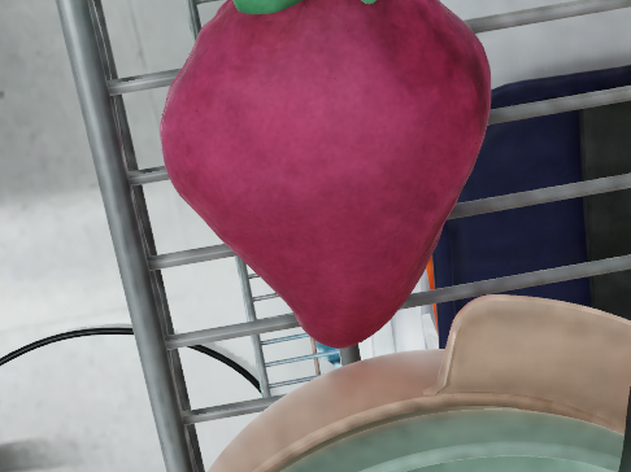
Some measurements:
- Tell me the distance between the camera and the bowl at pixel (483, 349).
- roughly 0.19 meters
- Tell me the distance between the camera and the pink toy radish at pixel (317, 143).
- roughly 0.19 meters
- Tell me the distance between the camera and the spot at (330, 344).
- roughly 0.22 meters
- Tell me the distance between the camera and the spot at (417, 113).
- roughly 0.19 meters
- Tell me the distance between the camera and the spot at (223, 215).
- roughly 0.20 meters
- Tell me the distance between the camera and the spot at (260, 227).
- roughly 0.20 meters
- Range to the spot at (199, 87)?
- roughly 0.20 meters
